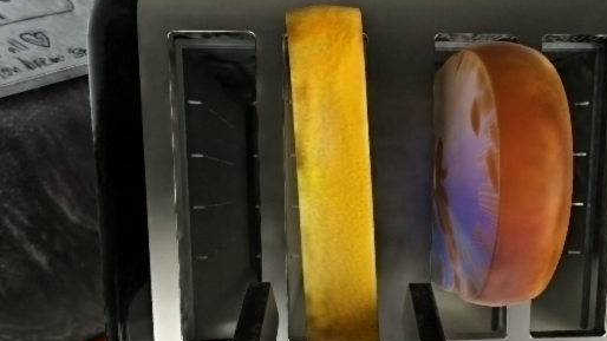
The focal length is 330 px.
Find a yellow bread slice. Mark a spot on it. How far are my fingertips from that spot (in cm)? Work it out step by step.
Where the fingertips would meet: pixel (340, 296), depth ≈ 11.0 cm
Yellow bread slice: pixel (334, 329), depth ≈ 9.9 cm
Ahead = object depth - fingertip depth = 9.9 - 11.0 = -1.1 cm
Right of the fingertips ≈ -0.2 cm
Down from the fingertips ≈ 0.7 cm
Straight-line distance = sqrt(ahead^2 + right^2 + down^2) = sqrt((-1.1)^2 + (-0.2)^2 + 0.7^2) = 1.3 cm
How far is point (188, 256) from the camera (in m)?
0.16
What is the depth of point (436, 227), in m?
0.16
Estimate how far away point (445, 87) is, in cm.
13.9
